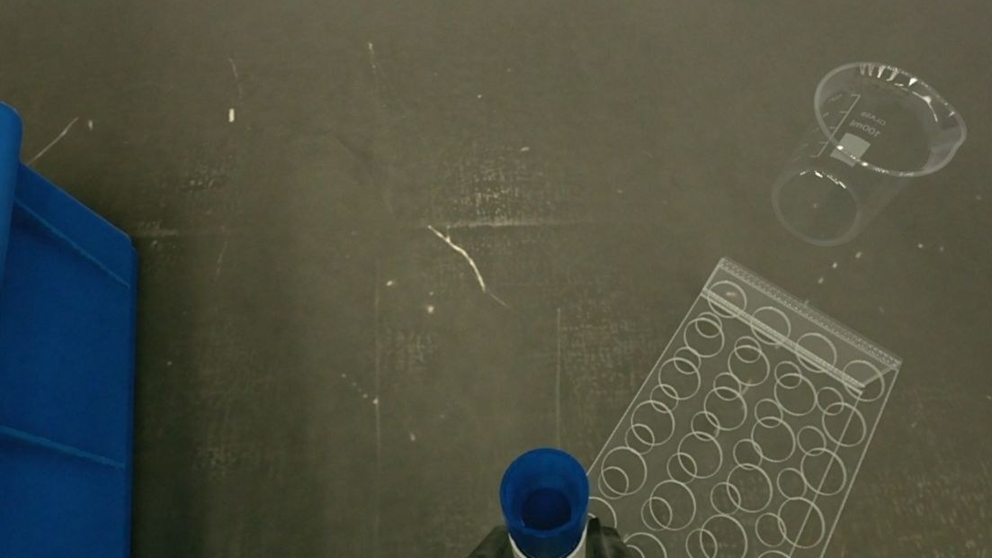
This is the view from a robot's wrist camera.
- required lateral move for the clear beaker at pixel x=833, y=178: right
- the clear test tube rack at pixel x=805, y=424 horizontal offset from tool tip: 8.5 centimeters to the right
- the clear beaker at pixel x=833, y=178 depth along approach from the fingertips: 16.1 centimeters
